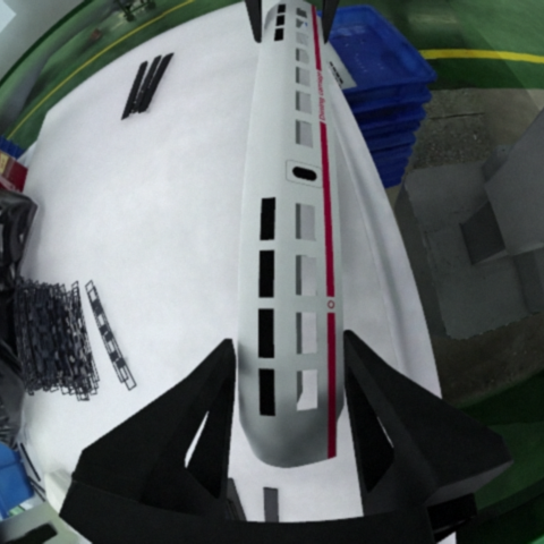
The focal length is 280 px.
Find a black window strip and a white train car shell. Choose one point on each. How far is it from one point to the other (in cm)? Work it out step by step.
Black window strip: pixel (119, 362), depth ~ 16.1 cm
White train car shell: pixel (270, 179), depth ~ 11.1 cm
Offset in the image plane ~ 15.2 cm
Depth offset = 16.1 - 11.1 = 5.0 cm
Total distance = sqrt(offset in the image plane**2 + depth offset**2) = sqrt(15.2**2 + 5.0**2) = 16.0 cm
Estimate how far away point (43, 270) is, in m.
0.193
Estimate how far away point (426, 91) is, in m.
0.503
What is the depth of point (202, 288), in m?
0.164
